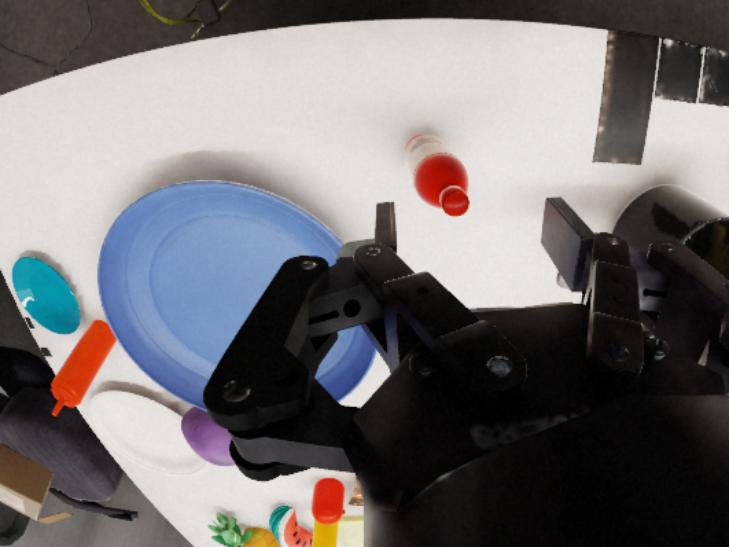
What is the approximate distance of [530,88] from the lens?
26.6 cm

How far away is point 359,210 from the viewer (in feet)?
1.059

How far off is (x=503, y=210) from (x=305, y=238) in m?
0.157

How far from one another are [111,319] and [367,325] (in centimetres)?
32.5

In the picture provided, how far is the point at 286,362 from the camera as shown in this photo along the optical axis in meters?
0.087

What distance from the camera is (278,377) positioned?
0.083 m

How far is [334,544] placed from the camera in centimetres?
51.9

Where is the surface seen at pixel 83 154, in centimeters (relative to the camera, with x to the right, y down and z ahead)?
(-24.1, -9.3, 29.8)

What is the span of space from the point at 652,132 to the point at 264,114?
30.7 centimetres

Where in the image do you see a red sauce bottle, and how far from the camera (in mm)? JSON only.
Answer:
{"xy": [434, 176], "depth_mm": 227}

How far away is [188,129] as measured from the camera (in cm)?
28.9

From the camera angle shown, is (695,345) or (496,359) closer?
(496,359)

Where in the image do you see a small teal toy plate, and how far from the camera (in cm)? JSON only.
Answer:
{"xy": [37, 298], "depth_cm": 38.1}

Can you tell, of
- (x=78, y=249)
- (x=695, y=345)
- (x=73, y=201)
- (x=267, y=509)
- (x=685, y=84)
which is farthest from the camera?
(x=267, y=509)

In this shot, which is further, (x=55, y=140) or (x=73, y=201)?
(x=73, y=201)

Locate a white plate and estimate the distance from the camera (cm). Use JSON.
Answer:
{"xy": [153, 437], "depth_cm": 50.2}

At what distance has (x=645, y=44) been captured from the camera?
0.238m

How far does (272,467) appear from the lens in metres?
0.087

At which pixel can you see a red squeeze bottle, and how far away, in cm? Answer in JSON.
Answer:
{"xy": [83, 370], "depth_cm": 34.4}

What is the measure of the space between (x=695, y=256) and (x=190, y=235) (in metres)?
0.335

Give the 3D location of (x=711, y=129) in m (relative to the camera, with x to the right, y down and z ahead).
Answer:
(0.304, -0.121, 0.269)
